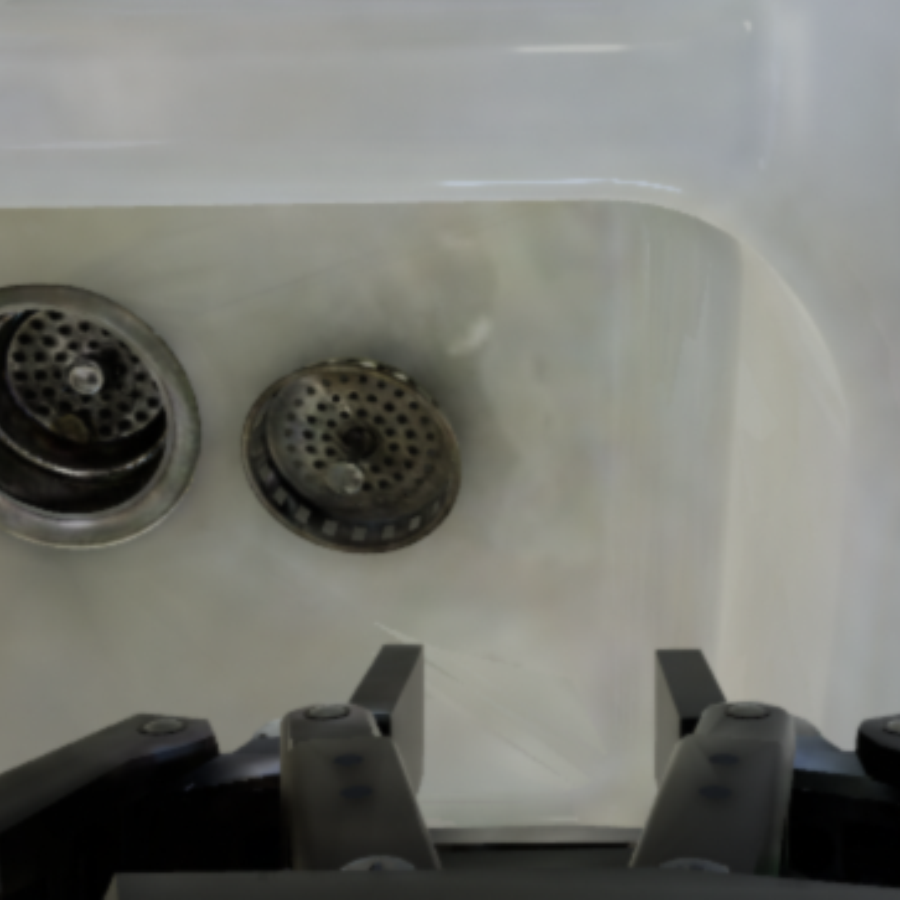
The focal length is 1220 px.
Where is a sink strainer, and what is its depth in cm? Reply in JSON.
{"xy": [375, 454], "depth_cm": 46.9}
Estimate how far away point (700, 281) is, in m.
0.439
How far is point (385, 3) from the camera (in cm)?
24.9
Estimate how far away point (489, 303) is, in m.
0.458
